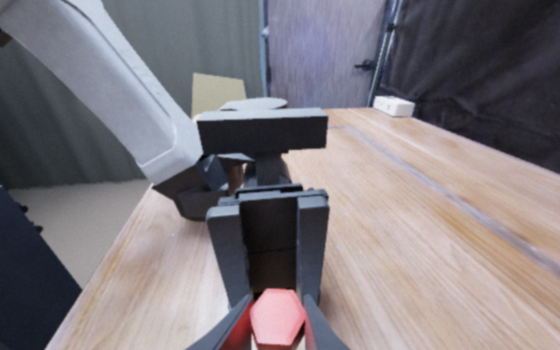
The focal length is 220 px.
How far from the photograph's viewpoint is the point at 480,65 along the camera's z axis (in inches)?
20.19

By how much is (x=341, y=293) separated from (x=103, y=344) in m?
0.194

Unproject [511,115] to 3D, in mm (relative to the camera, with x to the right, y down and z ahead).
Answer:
(529, -135, 454)

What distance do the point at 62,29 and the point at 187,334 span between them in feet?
0.825

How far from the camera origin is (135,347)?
0.570 feet

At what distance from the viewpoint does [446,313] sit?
0.181 meters

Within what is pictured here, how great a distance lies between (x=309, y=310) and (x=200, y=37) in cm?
191.3

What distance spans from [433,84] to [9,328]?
1104mm

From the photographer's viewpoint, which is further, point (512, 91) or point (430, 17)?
point (430, 17)

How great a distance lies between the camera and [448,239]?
0.823 feet

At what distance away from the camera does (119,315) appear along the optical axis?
194 mm

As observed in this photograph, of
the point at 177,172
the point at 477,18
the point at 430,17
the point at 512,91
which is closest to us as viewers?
the point at 177,172

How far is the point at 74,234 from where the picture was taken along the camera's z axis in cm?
150.8

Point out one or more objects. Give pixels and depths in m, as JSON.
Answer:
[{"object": "white power outlet box", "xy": [401, 109], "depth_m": 0.699}, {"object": "red screw", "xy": [286, 315], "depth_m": 0.091}]

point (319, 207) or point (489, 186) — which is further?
point (489, 186)

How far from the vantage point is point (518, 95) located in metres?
0.439

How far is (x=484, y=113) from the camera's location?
20.14 inches

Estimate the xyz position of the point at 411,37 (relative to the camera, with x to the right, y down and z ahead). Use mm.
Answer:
(481, -497, 740)
